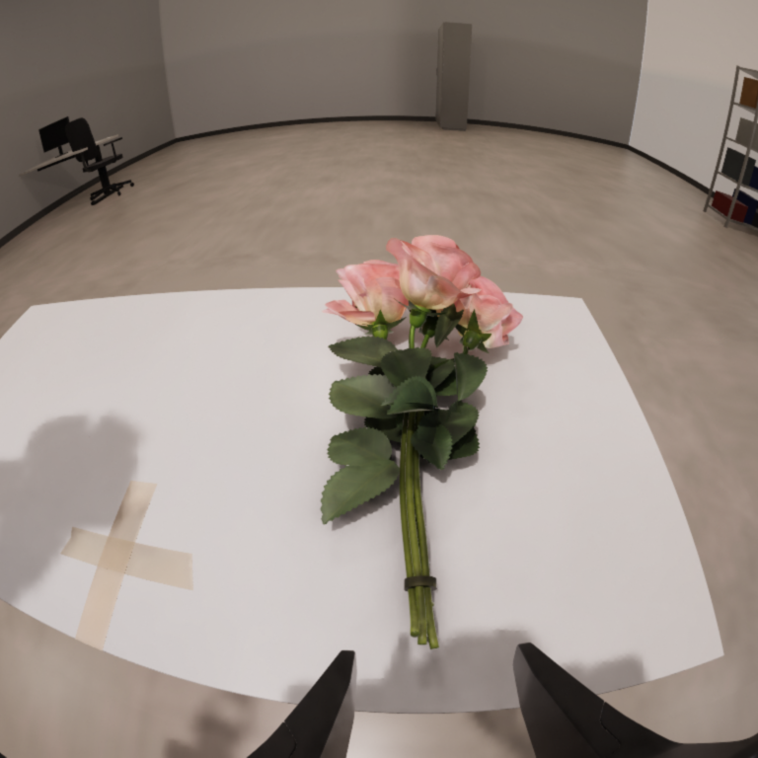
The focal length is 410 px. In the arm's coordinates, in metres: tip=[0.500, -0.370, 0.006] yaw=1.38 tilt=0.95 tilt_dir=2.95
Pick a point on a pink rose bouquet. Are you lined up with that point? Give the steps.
Pink rose bouquet: pixel (412, 282)
Spot straight below the gripper: (417, 683)
Error right in the picture ≈ 0.000 m
Error up in the picture ≈ 0.248 m
Picture right, in the arm's axes = (cos(yaw), sin(yaw)) = (cos(1.38), sin(1.38)) = (0.190, 0.982)
Picture up, in the arm's axes = (-sin(yaw), cos(yaw)) = (-0.982, 0.190)
Move = error right · picture right + error up · picture up = 0.000 · (0.190, 0.982) + 0.248 · (-0.982, 0.190) = (-0.244, 0.047) m
Goal = tip + move = (0.500, -0.370) + (-0.244, 0.047) = (0.256, -0.323) m
Length of the move = √((-0.244)² + 0.047²) = 0.248 m
Lined up (within 0.02 m)? 0.248 ≥ 0.02, so no
